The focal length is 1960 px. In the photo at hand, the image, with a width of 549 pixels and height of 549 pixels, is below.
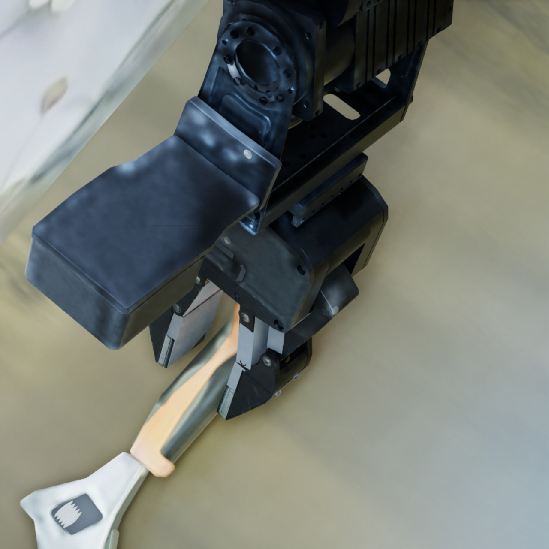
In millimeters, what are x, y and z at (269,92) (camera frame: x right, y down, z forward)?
(-2, -64, 684)

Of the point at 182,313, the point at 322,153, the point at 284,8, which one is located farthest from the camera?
the point at 182,313

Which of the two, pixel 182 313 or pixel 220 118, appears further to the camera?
pixel 182 313

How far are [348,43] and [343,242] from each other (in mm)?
104

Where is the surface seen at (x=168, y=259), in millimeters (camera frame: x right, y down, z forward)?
(-37, -5, 682)

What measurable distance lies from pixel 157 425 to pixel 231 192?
0.185 meters

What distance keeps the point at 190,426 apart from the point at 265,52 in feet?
0.771

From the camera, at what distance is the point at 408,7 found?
0.710 meters

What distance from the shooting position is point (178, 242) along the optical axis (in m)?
0.687

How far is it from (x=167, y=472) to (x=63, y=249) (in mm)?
205

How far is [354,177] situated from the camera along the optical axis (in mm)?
769

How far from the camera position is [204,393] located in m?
0.859

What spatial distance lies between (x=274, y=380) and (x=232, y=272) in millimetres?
62

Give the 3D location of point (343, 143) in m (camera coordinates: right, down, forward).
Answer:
(0.026, -0.050, 0.752)

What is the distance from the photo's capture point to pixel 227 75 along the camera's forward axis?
0.696 metres

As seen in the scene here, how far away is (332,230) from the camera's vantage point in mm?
764

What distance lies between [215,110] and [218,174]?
0.076 ft

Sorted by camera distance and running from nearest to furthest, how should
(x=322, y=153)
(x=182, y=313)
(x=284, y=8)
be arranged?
(x=284, y=8) → (x=322, y=153) → (x=182, y=313)

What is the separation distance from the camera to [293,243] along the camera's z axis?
753 mm

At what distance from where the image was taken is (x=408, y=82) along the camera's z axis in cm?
77.0

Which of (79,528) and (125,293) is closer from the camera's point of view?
(125,293)

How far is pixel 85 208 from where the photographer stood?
2.256 ft
